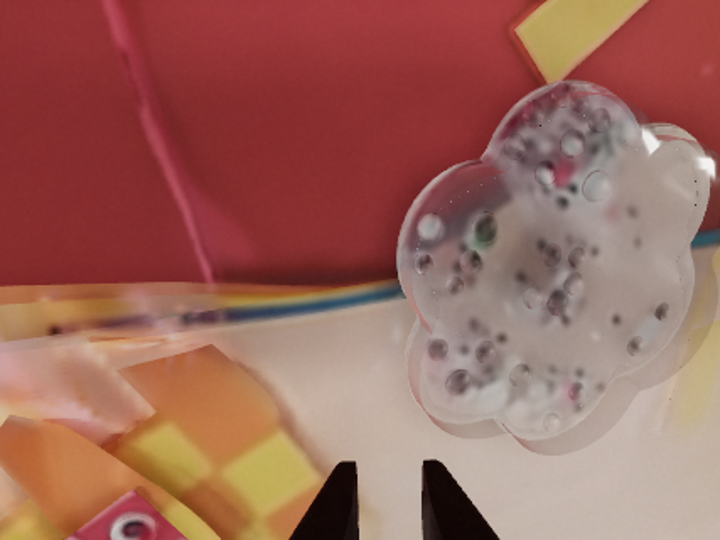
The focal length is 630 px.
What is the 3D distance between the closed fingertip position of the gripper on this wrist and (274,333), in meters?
0.06

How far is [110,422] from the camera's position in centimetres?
14.9

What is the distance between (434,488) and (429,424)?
9.0 centimetres

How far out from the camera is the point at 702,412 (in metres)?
0.22

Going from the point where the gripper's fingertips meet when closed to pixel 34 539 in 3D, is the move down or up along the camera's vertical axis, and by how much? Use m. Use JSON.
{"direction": "down", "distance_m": 0.026}

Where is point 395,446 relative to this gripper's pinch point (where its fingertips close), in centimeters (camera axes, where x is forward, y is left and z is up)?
(7.1, -0.5, -1.2)

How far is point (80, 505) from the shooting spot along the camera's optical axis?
0.15m

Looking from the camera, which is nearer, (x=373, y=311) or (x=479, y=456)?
(x=373, y=311)

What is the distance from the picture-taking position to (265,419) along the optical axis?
0.16 meters

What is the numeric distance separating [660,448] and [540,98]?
0.14m

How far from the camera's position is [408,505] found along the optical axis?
19.1cm

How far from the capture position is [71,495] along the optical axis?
0.485ft

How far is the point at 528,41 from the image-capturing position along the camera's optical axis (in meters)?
0.15

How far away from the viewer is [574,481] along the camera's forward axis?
8.36 inches

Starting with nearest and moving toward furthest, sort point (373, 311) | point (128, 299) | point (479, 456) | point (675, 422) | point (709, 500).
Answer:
point (128, 299), point (373, 311), point (479, 456), point (675, 422), point (709, 500)

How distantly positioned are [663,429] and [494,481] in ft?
0.21

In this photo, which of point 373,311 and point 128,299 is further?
point 373,311

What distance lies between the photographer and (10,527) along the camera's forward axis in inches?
5.82

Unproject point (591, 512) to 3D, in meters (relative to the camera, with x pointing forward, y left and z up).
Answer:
(0.221, -0.081, -0.084)

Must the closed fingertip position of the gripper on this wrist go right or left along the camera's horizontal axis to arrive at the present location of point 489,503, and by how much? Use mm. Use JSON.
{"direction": "right", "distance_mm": 36}

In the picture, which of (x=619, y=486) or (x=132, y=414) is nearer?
(x=132, y=414)

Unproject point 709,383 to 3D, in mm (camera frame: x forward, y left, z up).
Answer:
(216, -118, -39)

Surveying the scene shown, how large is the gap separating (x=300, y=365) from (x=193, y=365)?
2.7 centimetres

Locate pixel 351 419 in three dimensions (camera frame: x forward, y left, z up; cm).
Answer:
(17.2, 0.2, -4.1)

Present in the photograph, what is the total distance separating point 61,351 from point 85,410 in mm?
16

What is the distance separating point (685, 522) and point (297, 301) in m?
0.19

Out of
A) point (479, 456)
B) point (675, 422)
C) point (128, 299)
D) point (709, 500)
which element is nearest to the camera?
point (128, 299)
